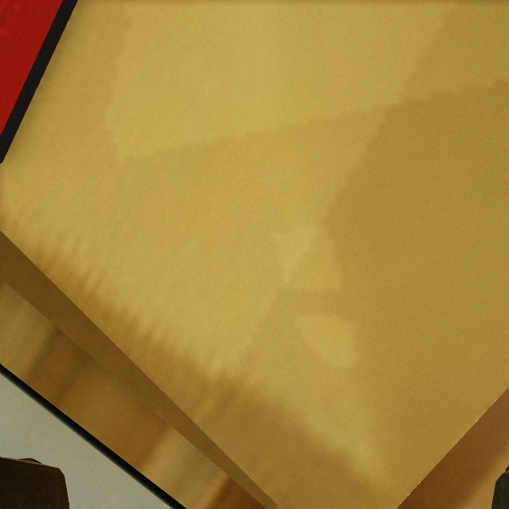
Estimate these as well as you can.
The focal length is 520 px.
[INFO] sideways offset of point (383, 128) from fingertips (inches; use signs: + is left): -1.1
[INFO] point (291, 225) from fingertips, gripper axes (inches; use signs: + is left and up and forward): -0.2, 0.7, 2.4
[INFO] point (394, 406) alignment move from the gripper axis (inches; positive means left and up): -1.2, -0.9
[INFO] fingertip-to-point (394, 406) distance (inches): 2.2
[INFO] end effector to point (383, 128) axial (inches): 2.5
